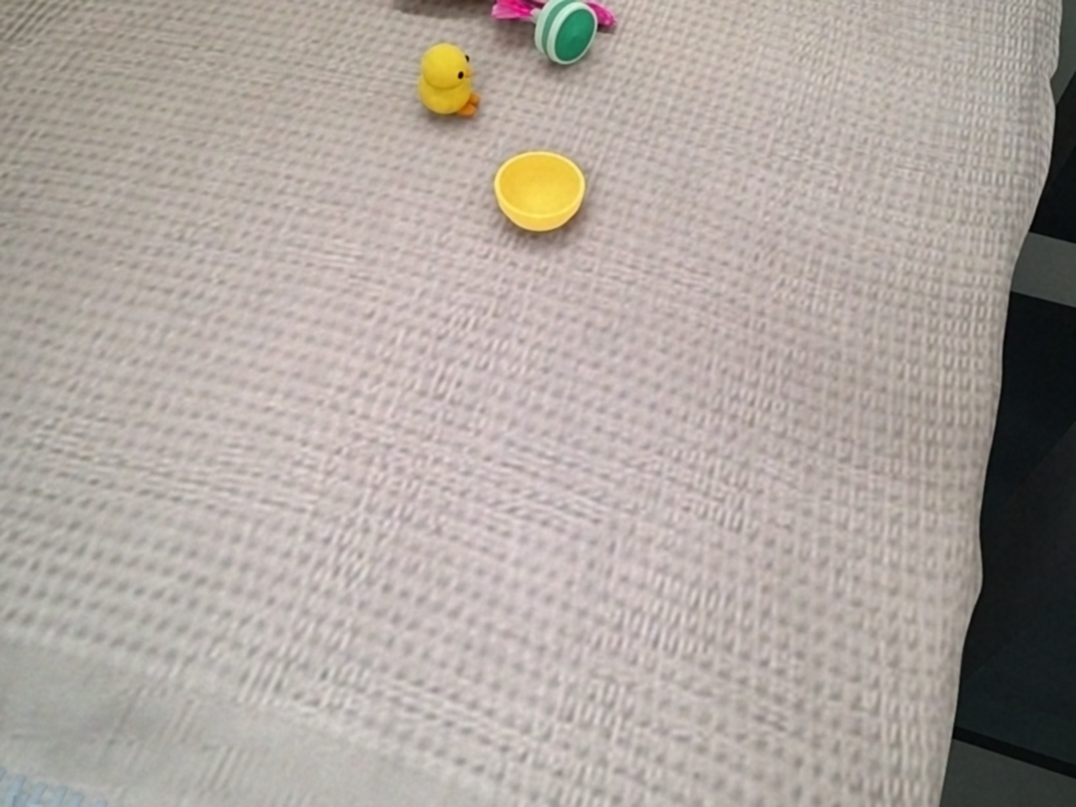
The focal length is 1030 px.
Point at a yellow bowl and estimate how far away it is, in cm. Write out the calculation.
Location: (528, 200)
Endpoints: (495, 191), (584, 191)
Span in pixels = 584 - 495 = 89 px
True span ~ 4.8 cm
Distance = focal length * true span / span in pixels = 1030 * 4.8 / 89 = 55.6 cm
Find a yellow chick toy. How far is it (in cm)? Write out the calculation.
Location: (449, 74)
Endpoints: (446, 113), (454, 46)
Span in pixels = sqrt((454 - 446)**2 + (113 - 46)**2) = 67 px
True span ~ 3.7 cm
Distance = focal length * true span / span in pixels = 1030 * 3.7 / 67 = 56.9 cm
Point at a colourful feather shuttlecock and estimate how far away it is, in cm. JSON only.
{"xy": [553, 33], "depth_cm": 61.1}
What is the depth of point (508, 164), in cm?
56.5
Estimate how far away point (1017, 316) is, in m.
1.24
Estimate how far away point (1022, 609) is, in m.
0.71
